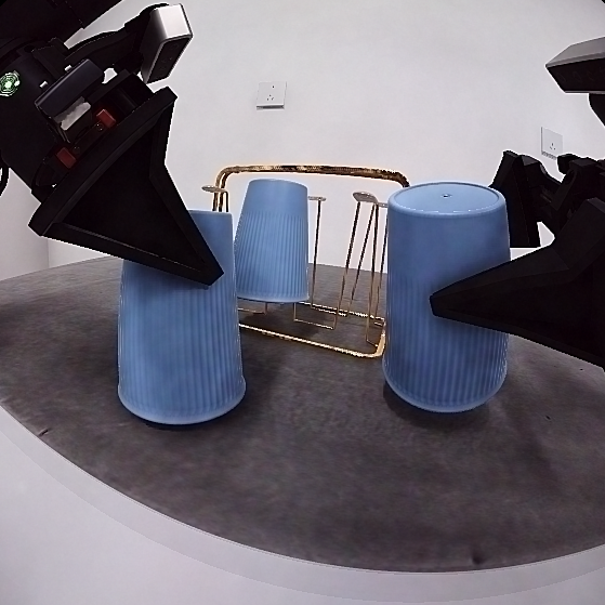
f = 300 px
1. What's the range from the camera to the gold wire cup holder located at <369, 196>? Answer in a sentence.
The picture puts the gold wire cup holder located at <369, 196> at a depth of 231 mm.
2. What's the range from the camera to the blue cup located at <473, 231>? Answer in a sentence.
The picture puts the blue cup located at <473, 231> at a depth of 101 mm.
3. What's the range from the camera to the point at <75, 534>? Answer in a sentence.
The picture puts the point at <75, 534> at a depth of 64 mm.
